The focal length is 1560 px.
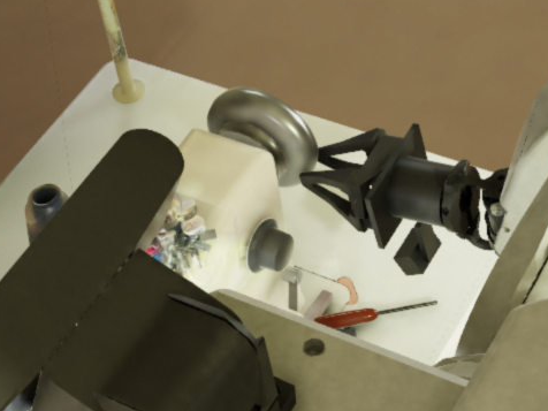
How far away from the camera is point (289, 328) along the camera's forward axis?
2.279 ft

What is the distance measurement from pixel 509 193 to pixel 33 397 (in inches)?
29.93

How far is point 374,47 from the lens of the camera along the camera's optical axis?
9.836ft

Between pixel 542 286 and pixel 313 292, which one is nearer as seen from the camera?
pixel 542 286

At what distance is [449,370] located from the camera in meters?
0.741

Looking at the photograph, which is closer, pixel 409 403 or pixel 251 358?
pixel 251 358

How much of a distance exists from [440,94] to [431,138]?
4.45 inches

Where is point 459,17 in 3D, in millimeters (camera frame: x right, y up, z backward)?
(358, 362, -3026)

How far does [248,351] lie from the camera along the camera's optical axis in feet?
2.002

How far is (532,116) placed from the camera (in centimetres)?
131.4

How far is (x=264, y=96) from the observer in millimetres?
1465

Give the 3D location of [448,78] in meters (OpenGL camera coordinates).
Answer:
(0.324, 0.235, -2.916)

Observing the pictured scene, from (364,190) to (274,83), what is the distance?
1555mm

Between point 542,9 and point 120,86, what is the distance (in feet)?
4.522

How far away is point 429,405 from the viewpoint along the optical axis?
0.659 meters

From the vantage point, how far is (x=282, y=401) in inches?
25.94

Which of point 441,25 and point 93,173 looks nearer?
point 93,173
